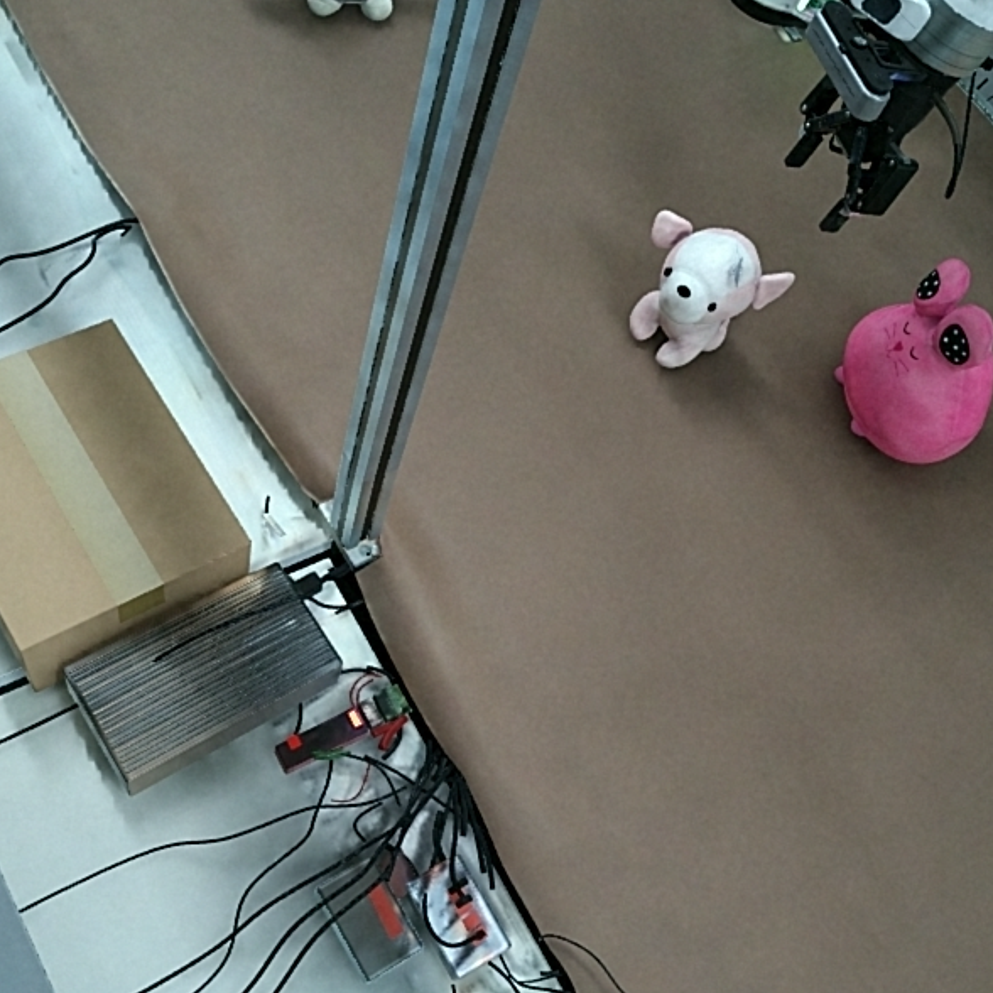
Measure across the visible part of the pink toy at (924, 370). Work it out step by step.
True size ≈ 18.1 cm
Edge pixels: (881, 309), (972, 438)
Apparent size = √((972 - 881)² + (438 - 309)²) = 158 px
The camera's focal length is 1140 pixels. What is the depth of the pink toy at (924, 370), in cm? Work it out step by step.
Depth = focal length × true size / apparent size = 1140 × 18.1 / 158 = 130.6 cm
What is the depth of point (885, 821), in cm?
116.4
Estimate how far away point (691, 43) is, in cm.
160.9
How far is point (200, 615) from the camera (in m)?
1.09
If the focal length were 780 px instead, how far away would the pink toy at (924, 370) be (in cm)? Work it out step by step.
Depth = focal length × true size / apparent size = 780 × 18.1 / 158 = 89.4 cm
